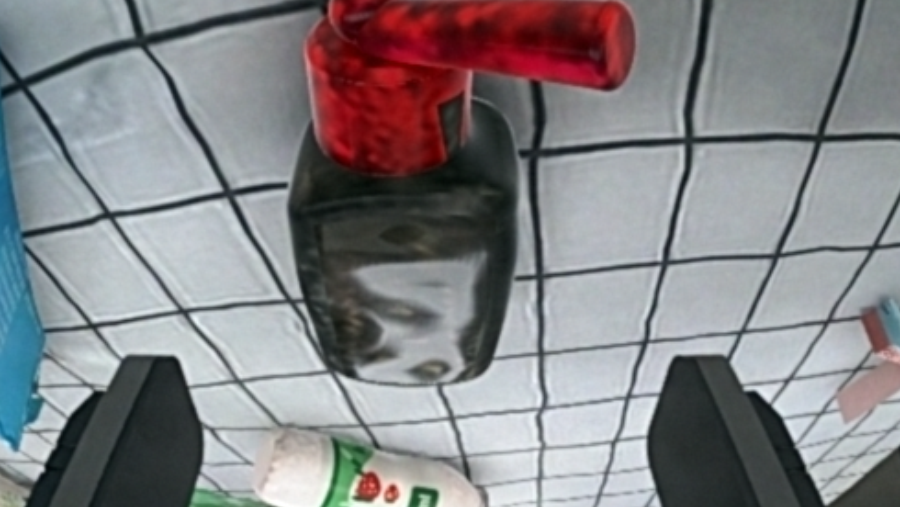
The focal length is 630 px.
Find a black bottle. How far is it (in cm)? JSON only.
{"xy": [421, 237], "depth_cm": 12.1}
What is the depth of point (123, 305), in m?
0.191
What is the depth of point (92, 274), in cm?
17.8
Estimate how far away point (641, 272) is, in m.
0.182
